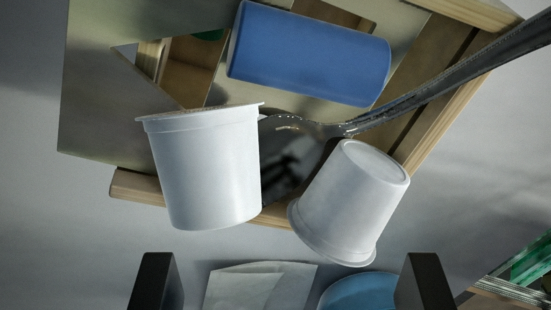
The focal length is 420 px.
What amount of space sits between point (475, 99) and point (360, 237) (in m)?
0.226

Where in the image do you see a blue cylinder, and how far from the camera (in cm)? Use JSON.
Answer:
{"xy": [262, 33], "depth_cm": 14.2}

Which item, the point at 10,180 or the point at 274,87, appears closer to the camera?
the point at 274,87

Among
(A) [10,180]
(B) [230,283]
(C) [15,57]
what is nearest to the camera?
(C) [15,57]

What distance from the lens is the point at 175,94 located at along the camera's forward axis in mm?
275

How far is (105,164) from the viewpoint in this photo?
375mm

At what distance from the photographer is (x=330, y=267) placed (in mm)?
499

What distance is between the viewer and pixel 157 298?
0.092m

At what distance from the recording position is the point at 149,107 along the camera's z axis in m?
0.187

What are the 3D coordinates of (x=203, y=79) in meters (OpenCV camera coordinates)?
(-0.052, -0.055, 0.301)

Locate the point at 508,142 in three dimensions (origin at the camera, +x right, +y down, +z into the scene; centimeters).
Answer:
(21.7, -1.1, 38.6)

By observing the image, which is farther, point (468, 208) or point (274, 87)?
point (468, 208)

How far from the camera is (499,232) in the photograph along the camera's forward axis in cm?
47.4

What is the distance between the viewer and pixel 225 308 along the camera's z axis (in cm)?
53.8

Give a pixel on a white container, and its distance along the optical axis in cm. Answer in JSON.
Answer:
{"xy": [340, 193], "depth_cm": 18.4}

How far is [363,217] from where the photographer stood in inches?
7.25

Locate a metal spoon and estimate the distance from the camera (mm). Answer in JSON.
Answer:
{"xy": [284, 160], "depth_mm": 212}

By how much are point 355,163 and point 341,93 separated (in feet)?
0.124

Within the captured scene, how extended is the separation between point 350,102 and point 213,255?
35.2cm

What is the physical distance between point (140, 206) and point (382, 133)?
10.79 inches
